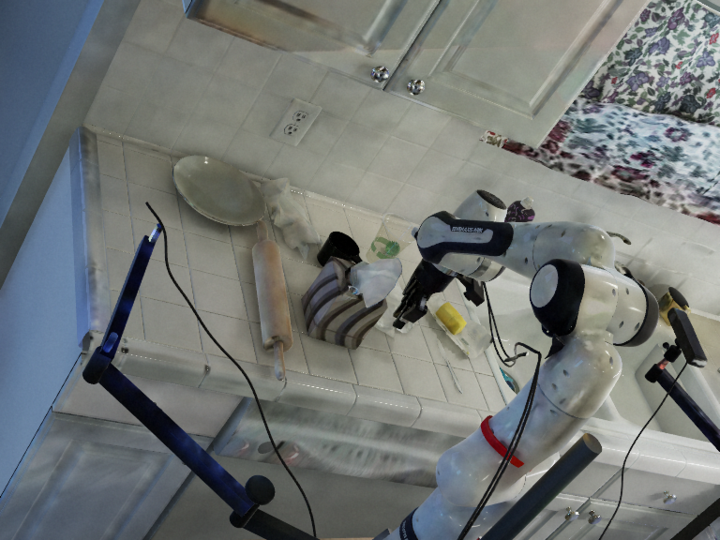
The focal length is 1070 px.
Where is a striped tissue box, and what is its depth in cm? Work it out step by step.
Location: (337, 300)
Opposite edges: (311, 285), (372, 328)
Size in pixels = sqrt((372 - 311)^2 + (328 - 285)^2) = 75 px
Physical size: about 15.4 cm
Distance = focal length * physical size / size in pixels = 1070 * 15.4 / 75 = 219.7 cm
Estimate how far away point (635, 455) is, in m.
2.464
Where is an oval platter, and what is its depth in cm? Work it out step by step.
Location: (210, 196)
Opposite edges: (174, 164), (262, 217)
Size in pixels = sqrt((262 - 174)^2 + (217 - 164)^2) = 103 px
Physical size: about 21.7 cm
Distance = focal length * physical size / size in pixels = 1070 * 21.7 / 103 = 225.4 cm
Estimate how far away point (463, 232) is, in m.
1.912
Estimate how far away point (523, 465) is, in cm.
169.5
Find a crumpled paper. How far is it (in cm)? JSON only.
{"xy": [296, 232], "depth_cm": 234.7}
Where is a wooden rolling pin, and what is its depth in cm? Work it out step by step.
Location: (273, 322)
Opposite edges: (257, 302), (286, 298)
Size in pixels = sqrt((286 - 257)^2 + (302 - 298)^2) = 29 px
Physical size: about 5.7 cm
Distance = focal length * physical size / size in pixels = 1070 * 5.7 / 29 = 210.3 cm
